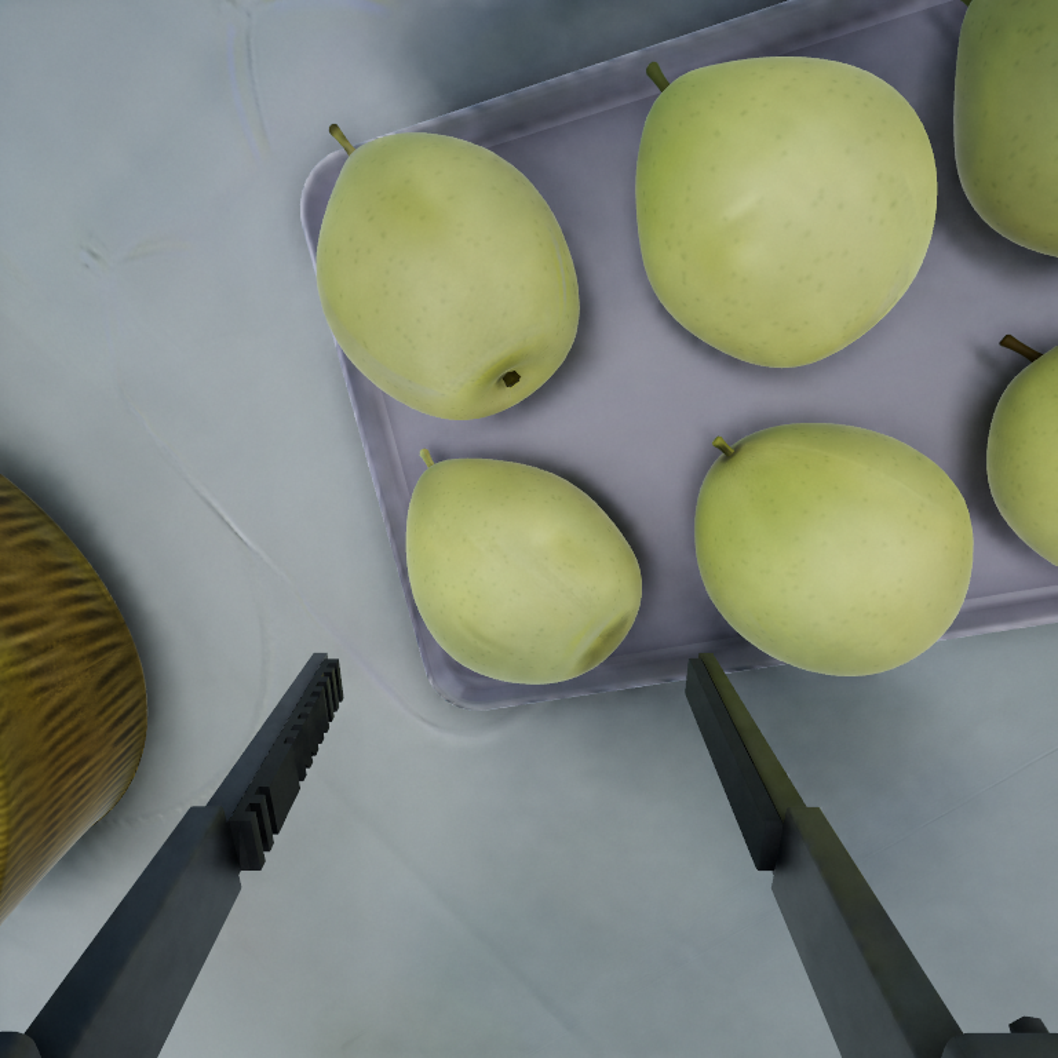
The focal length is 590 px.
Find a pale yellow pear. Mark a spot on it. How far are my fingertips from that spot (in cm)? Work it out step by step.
Where the fingertips would meet: pixel (513, 675), depth ≈ 15.8 cm
Pale yellow pear: pixel (438, 309), depth ≈ 15.3 cm
Forward = object depth - fingertip depth = 15.3 - 15.8 = -0.5 cm
Right of the fingertips ≈ -1.9 cm
Down from the fingertips ≈ -9.5 cm
Straight-line distance = √(forward² + right² + down²) = √((-0.5)² + (-1.9)² + (-9.5)²) = 9.7 cm
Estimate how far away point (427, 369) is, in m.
0.163
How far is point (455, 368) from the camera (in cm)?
16.2
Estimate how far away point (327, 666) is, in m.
0.151
